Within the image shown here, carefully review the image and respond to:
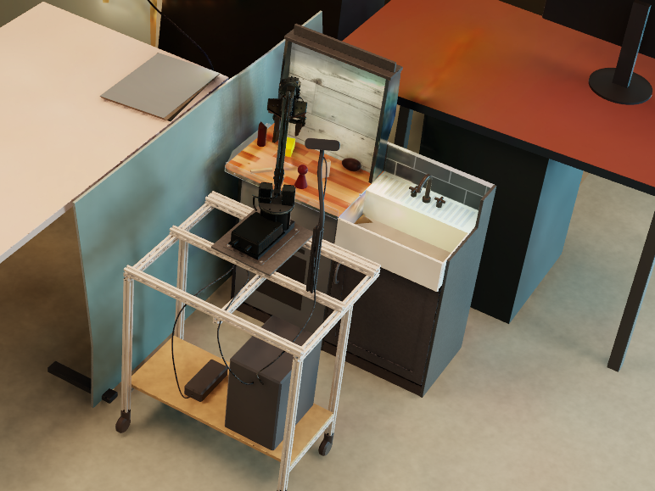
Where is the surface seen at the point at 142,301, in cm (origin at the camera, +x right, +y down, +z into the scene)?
(-53.8, 16.3, 424.8)

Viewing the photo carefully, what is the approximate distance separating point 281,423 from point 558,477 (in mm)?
870

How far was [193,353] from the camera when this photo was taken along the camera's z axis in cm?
420.6

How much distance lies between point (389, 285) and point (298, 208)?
0.35 m

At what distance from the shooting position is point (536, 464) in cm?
424.1

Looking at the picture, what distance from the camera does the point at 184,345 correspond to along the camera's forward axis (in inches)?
166.40

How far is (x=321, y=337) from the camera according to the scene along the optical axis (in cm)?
372.6

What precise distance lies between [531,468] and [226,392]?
0.91 meters

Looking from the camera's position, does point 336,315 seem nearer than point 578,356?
Yes

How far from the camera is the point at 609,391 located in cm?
451.3

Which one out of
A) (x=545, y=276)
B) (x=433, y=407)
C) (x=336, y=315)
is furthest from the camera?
(x=545, y=276)

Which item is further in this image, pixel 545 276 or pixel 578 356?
pixel 545 276

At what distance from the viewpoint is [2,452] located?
13.340ft

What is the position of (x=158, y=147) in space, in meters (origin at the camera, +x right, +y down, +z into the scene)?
(-0.474, -0.276, 4.081)

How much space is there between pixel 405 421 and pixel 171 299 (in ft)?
2.60

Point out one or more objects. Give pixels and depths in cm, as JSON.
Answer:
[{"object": "grey rectangular slab", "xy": [159, 80], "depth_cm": 430.2}]

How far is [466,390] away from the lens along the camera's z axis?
4.45 meters

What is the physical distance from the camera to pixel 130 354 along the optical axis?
400.1cm
